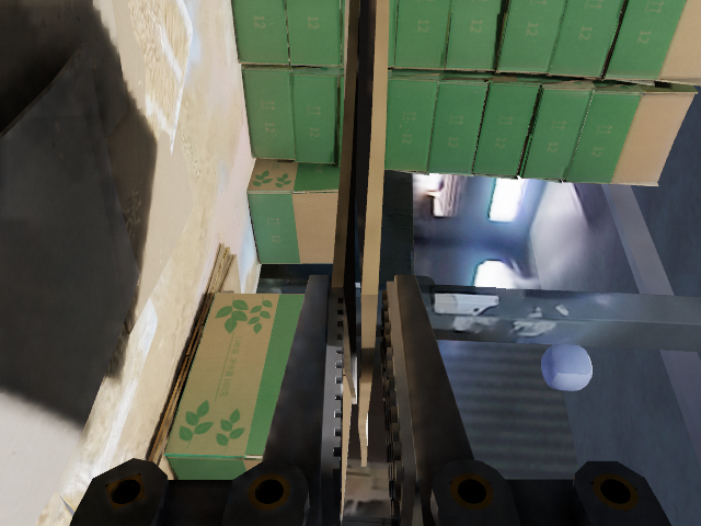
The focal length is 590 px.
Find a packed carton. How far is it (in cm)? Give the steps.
Position in the image: (269, 45)
Opposite edges: (234, 34), (286, 30)
Apparent size = √((286 - 234)² + (34 - 30)²) = 52 px
Actual size ≈ 8.9 cm
Depth = focal length · actual size / apparent size = 590 · 8.9 / 52 = 101.0 cm
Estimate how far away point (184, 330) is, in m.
0.787
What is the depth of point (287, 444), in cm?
9.6
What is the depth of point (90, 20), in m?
0.333
